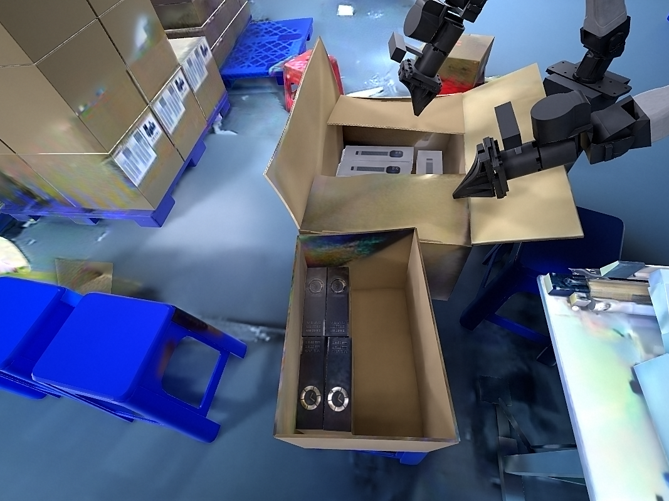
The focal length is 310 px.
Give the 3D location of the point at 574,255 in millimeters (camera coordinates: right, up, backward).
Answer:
(647, -14, -871)

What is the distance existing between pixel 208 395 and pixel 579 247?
1.196 m

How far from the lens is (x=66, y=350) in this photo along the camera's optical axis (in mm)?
786

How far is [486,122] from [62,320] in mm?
1322

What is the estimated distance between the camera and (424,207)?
2.229 feet

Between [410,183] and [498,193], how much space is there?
18.4 cm

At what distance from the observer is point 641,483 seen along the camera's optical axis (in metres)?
0.387

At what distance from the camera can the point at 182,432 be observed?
0.943 m

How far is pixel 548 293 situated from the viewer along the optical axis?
1.741 ft

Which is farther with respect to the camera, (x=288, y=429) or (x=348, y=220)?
(x=348, y=220)

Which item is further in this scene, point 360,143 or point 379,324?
point 360,143

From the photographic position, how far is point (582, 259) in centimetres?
86.3

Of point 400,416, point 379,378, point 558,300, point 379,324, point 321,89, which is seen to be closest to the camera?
point 558,300

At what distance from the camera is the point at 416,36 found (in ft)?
2.130

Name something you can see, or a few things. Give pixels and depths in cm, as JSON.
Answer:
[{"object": "black watch box", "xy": [340, 394], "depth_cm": 52.2}, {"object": "cardboard box", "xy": [416, 422], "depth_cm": 60.2}]

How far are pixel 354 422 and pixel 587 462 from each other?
354 mm

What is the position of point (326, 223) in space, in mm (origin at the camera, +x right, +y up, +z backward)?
(-17, 59, -680)

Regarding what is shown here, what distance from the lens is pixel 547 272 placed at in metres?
0.851
